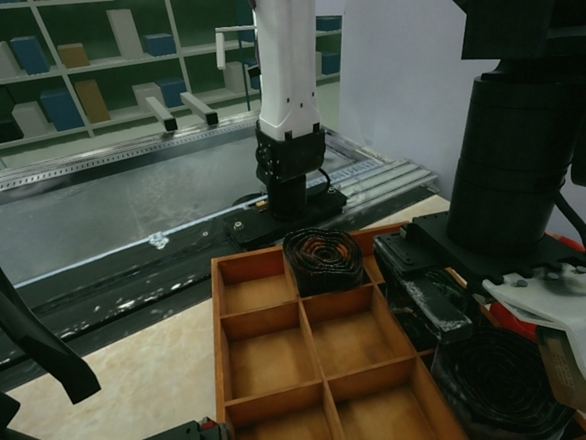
The point at (495, 331) vs the point at (555, 82): is the first one farther from the camera? Answer in JSON.
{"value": true}
Does the point at (387, 178) appear closer to the camera than the black spiral coil at (339, 268) in this picture? Answer in JSON.
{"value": false}
How far does the camera sit from the point at (488, 95), in mm? Answer in JSON.
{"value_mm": 167}
What is the depth value of the point at (146, 350), in mm? Answer in JSON.
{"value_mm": 345}
Is the point at (37, 252) less than 900 mm from the camera? Answer in JSON.
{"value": true}
